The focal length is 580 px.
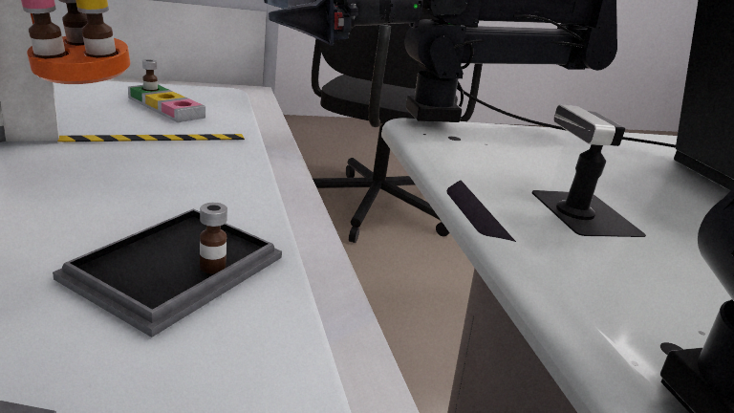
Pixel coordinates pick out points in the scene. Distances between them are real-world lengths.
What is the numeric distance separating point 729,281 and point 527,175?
0.443 metres

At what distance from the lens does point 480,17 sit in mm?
818

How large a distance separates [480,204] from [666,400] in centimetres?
29.3

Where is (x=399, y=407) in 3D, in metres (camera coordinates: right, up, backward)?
(0.021, -0.128, -0.368)

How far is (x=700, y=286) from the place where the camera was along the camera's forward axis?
20.63 inches

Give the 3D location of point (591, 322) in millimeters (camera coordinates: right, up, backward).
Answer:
(174, -90, -446)

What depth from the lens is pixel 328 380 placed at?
299 millimetres

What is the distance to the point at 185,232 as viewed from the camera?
40.0 centimetres

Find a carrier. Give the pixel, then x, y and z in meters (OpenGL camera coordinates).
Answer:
(97, 72), at (-0.153, 0.076, -0.326)

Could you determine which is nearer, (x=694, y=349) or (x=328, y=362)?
(x=328, y=362)

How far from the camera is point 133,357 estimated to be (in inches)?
11.65

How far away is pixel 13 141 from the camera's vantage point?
0.520 metres

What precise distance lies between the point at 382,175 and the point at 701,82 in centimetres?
151.5

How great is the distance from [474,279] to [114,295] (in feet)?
2.072

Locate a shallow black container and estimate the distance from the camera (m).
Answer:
(163,268), 0.358 m

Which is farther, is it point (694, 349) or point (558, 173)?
point (558, 173)

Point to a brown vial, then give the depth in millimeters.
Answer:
[97,44], 325 millimeters

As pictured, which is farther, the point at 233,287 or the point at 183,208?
the point at 183,208

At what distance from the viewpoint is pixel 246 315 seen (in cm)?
33.9

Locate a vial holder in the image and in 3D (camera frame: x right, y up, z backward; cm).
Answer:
[184, 108], at (-19.7, 10.6, -62.2)

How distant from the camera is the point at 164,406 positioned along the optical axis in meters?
0.269
